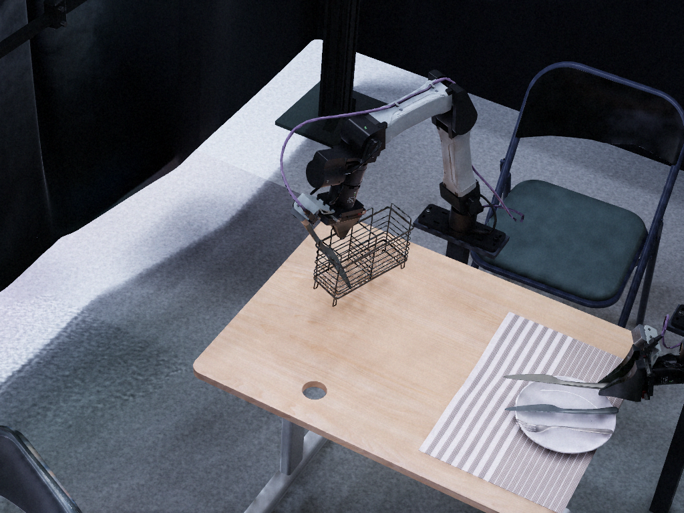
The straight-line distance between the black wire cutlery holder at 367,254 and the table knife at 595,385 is 54cm.
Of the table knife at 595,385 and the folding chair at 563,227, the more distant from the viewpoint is the folding chair.
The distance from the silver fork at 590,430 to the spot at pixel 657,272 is 143cm.
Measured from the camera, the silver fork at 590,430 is 276cm away.
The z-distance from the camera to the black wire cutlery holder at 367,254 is 290cm.
